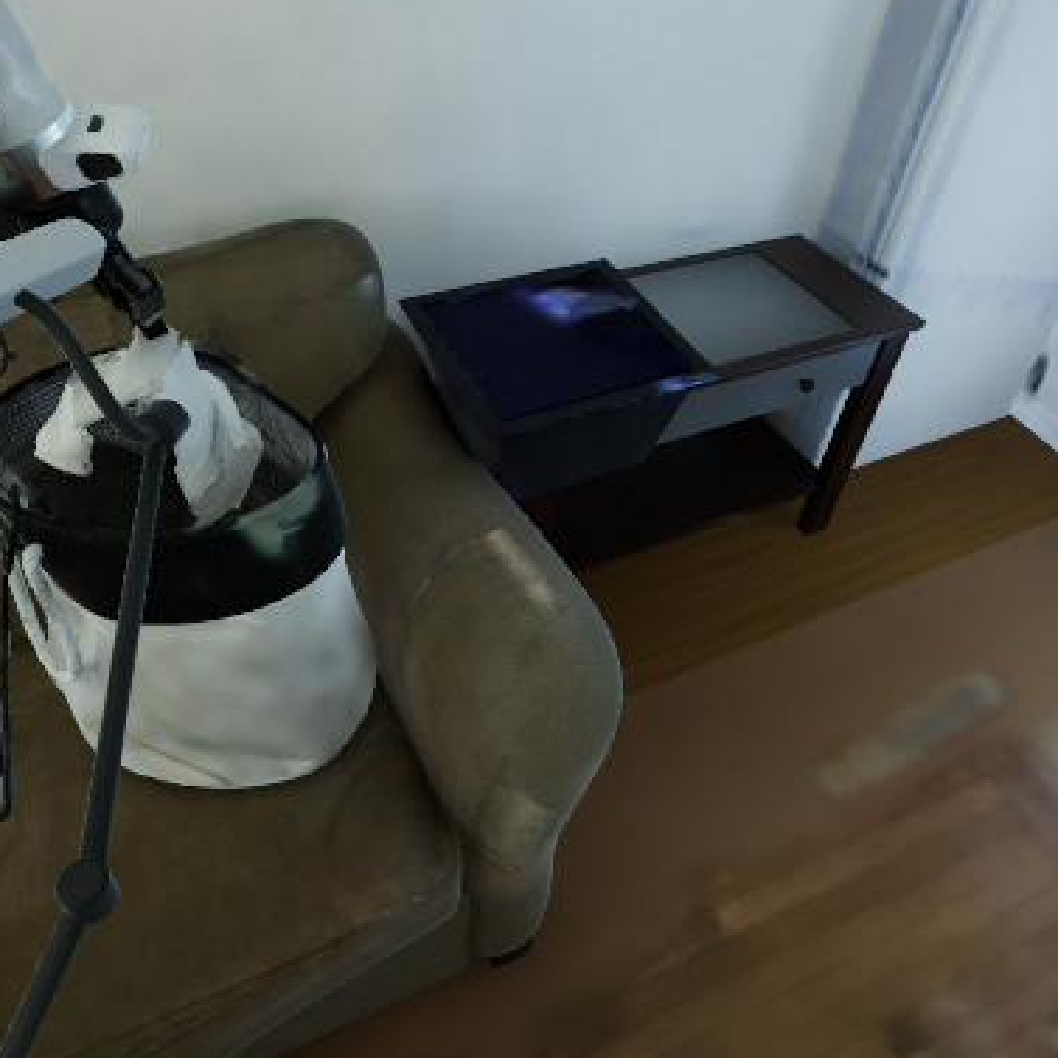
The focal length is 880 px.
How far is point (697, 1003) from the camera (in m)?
1.402
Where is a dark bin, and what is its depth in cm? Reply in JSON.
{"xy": [587, 447], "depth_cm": 129.7}
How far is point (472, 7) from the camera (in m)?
1.393
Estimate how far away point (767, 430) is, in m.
2.233
